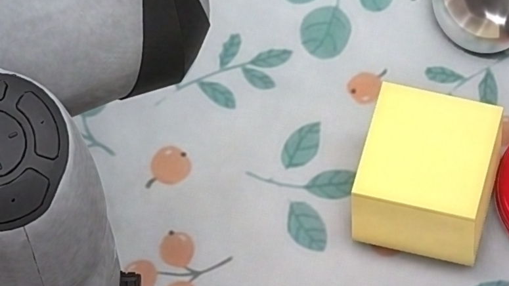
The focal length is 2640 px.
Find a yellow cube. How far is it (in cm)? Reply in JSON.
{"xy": [420, 132], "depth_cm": 147.2}
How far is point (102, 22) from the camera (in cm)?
123.6
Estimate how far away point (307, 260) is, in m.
1.513
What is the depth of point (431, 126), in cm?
147.4
